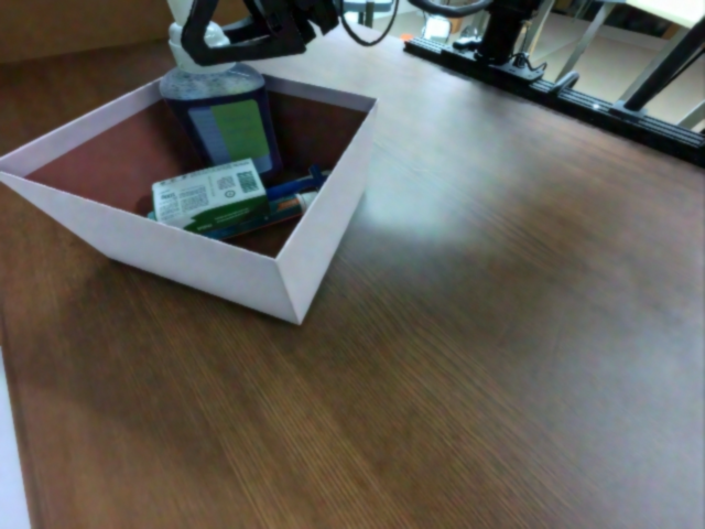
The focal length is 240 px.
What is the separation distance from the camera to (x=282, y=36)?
0.173 m

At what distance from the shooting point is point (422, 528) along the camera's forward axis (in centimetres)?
13.2

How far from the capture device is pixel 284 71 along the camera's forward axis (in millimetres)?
467

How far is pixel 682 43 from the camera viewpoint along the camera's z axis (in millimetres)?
322

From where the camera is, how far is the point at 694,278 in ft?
0.779

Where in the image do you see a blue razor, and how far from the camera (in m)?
(299, 184), 0.245 m

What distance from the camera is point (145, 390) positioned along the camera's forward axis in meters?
0.161

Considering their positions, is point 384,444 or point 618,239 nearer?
point 384,444

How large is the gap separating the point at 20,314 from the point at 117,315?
0.236 ft

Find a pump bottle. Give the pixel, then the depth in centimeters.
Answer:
(216, 126), 21.0 centimeters

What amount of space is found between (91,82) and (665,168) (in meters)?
0.909

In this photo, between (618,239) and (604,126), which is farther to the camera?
(604,126)

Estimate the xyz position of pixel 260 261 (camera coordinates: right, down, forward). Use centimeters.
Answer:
(-4.6, -0.1, 11.9)

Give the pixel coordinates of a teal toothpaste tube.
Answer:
(291, 208)

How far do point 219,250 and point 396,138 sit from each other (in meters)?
0.320

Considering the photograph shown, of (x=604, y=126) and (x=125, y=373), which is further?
(x=604, y=126)

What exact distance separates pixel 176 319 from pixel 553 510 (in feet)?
0.917

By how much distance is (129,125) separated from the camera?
20.2cm

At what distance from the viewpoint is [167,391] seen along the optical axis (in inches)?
6.36

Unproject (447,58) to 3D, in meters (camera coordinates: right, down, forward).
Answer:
(0.203, -0.437, 0.507)
